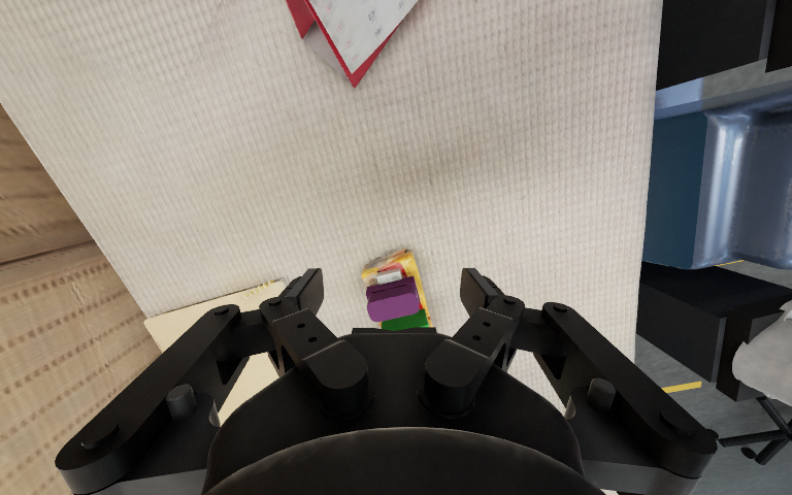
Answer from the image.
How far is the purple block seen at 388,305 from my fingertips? Approximately 0.134 m
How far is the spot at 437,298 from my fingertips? Approximately 0.224 m
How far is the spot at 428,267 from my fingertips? Approximately 0.197 m
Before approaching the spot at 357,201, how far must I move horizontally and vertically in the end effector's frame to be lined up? Left by 0.043 m; up by 0.028 m
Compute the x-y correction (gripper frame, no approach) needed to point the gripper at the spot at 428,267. Right by 0.053 m; down by 0.066 m
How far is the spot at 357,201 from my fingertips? Approximately 0.184 m
